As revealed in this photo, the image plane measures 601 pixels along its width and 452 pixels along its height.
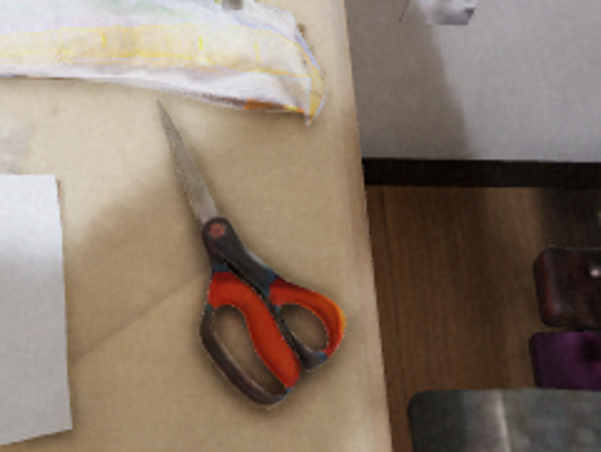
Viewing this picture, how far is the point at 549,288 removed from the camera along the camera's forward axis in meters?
1.60

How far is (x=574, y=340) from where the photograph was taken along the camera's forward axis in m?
1.60

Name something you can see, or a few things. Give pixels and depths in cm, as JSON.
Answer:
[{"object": "scissors", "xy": [265, 333], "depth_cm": 73.0}]

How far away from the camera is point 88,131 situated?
2.568 feet

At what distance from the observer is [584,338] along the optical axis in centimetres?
160.1

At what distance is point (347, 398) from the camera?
2.397 ft

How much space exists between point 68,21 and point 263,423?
0.921ft

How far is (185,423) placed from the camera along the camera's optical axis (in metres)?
0.71

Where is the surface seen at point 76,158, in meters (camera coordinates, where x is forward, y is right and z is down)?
(0.773, -0.138, -0.041)

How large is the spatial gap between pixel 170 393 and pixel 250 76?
21.0 cm

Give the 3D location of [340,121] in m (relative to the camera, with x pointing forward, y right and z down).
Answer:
(0.816, 0.025, -0.067)

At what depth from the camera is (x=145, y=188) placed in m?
0.77

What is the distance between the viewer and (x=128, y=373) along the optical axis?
716mm
